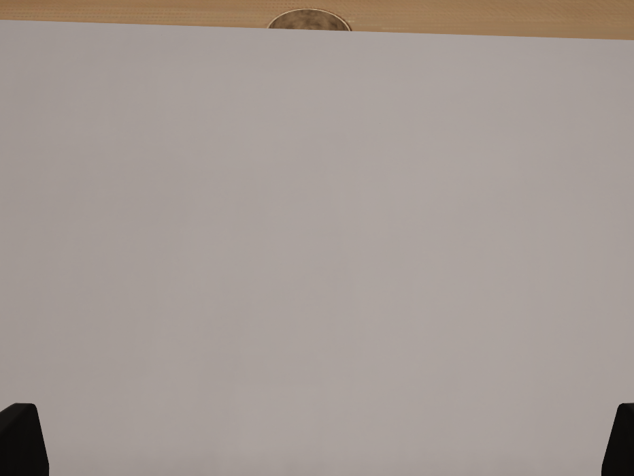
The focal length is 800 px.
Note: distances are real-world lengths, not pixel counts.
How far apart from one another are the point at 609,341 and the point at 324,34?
0.684 feet

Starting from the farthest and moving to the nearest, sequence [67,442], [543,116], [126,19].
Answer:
[126,19] > [543,116] > [67,442]

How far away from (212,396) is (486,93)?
0.200 m

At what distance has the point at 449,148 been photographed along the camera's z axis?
36.3 cm

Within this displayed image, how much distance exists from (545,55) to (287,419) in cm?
23.4

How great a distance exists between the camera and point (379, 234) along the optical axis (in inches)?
13.10

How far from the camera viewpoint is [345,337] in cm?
30.3

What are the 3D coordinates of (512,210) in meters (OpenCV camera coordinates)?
(0.084, -0.012, 0.342)

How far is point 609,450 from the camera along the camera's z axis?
111 millimetres

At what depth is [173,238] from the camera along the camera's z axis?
0.330 meters

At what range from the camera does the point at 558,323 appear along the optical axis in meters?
0.309

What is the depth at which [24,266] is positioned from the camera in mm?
320

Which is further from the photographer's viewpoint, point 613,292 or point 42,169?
point 42,169

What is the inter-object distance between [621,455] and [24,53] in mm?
363

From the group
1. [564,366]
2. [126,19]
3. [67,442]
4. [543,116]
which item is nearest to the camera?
[67,442]

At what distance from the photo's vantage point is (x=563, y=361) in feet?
0.981

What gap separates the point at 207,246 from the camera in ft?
1.075

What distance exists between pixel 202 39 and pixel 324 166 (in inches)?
4.12

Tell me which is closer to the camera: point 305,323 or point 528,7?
point 305,323

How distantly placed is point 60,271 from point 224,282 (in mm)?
66

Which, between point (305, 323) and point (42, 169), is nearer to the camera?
point (305, 323)

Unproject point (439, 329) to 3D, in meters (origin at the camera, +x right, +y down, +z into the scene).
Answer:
(0.047, 0.035, 0.306)

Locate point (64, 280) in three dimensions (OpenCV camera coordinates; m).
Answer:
(-0.100, 0.017, 0.316)
